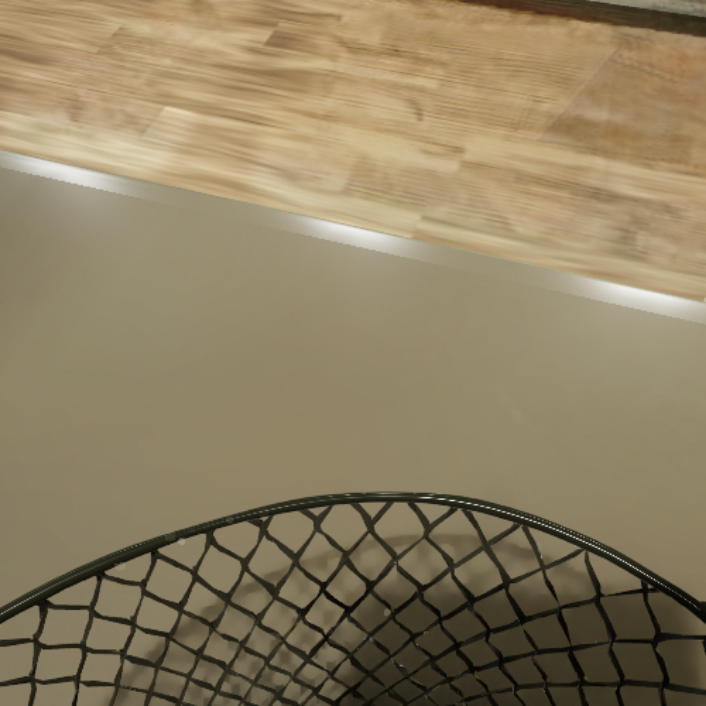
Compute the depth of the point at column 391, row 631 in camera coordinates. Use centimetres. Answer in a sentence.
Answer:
Seen from the camera, the point at column 391, row 631 lies at a depth of 23.4 cm.
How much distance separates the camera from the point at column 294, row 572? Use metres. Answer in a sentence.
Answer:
Relative to the camera, the point at column 294, row 572 sits at a depth of 0.249 m.
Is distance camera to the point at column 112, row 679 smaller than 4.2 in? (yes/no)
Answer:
No
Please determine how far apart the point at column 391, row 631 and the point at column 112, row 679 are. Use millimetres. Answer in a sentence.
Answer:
From the point at column 391, row 631 to the point at column 112, row 679 it is 95 mm.
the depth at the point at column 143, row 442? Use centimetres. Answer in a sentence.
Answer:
In this image, the depth of the point at column 143, row 442 is roughly 28.4 cm.
